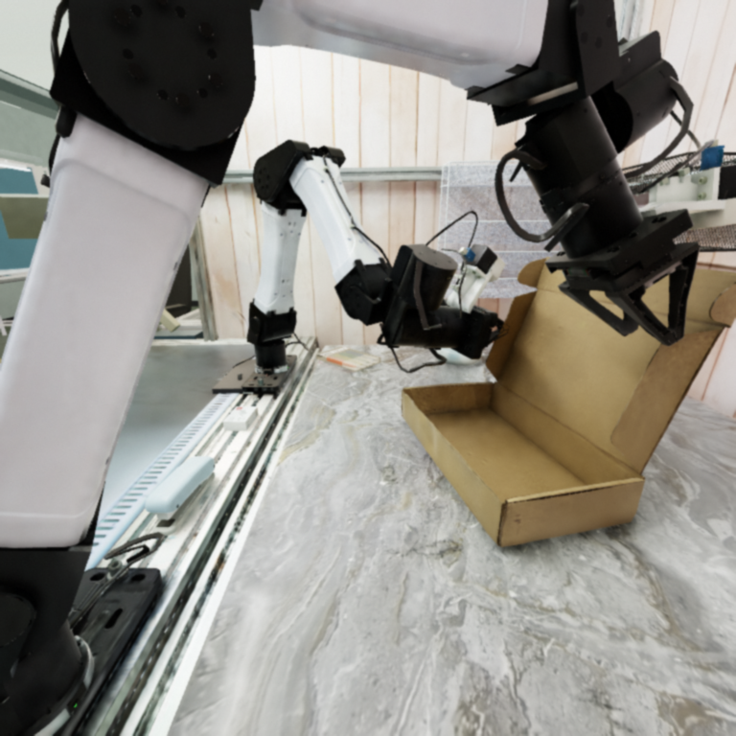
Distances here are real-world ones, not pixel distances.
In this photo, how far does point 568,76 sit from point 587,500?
34.7 centimetres

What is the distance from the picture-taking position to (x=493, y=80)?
0.844 ft

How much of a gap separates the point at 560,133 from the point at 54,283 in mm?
326

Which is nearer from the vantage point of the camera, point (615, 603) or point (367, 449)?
point (615, 603)

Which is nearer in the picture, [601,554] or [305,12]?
[305,12]

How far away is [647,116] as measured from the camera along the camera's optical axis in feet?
0.97

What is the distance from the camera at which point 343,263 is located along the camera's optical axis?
0.53 metres

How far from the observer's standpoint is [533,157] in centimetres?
28.0

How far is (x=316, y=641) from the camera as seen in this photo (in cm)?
28.7

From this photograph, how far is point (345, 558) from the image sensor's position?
1.179 ft

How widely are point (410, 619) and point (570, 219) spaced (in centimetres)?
33.9

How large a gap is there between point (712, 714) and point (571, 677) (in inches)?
3.16

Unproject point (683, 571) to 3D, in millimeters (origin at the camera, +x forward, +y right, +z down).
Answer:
(338, 280, 181)

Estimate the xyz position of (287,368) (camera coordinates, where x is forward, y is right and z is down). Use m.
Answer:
(0.803, -0.169, 0.001)

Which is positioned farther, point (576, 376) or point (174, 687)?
point (576, 376)

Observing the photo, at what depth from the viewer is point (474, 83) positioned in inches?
10.39

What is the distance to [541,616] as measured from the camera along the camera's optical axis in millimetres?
301
